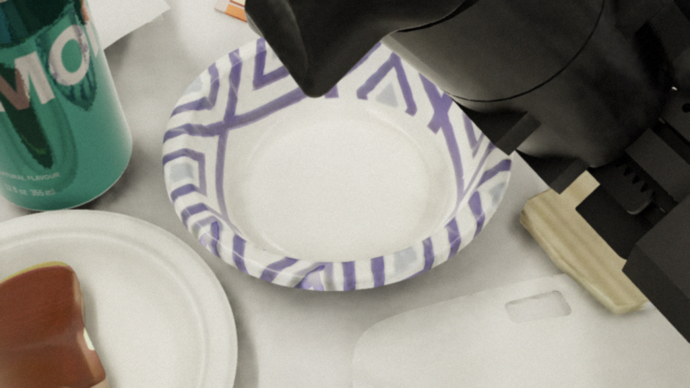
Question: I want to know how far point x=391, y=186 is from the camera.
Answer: 431 mm

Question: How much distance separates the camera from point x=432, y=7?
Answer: 205 mm

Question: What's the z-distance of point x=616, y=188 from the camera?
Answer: 297 mm

